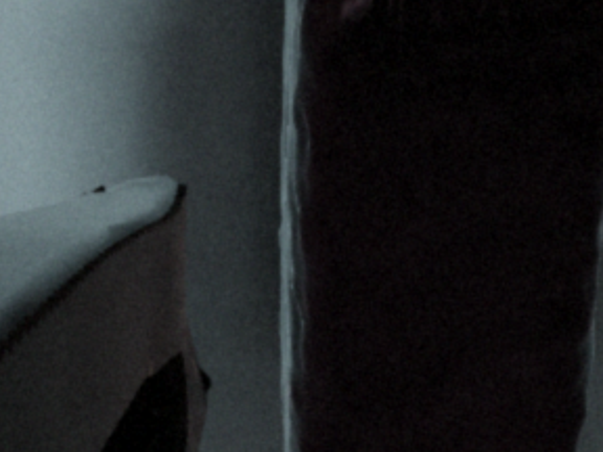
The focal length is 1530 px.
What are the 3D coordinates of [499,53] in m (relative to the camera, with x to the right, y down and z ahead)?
(0.014, -0.012, 0.108)

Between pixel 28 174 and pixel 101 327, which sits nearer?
pixel 101 327

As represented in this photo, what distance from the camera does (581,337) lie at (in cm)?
12.1

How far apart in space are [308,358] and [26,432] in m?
0.081

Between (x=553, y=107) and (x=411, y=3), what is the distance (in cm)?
1.3

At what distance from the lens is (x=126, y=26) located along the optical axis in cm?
15.0

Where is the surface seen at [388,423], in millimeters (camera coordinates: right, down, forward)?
(7, 16, 125)

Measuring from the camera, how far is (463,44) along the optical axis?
0.355 feet

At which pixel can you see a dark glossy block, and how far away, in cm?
(398,61), 10.8 cm

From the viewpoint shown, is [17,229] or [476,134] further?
[476,134]

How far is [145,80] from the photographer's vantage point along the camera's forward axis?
0.153 meters

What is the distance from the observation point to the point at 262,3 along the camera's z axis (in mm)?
149

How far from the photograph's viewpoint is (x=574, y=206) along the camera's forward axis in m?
0.114

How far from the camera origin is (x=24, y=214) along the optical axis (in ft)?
0.242

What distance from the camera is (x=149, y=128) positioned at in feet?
0.509

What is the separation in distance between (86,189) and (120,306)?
0.097m

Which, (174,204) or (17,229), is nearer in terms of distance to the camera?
(17,229)
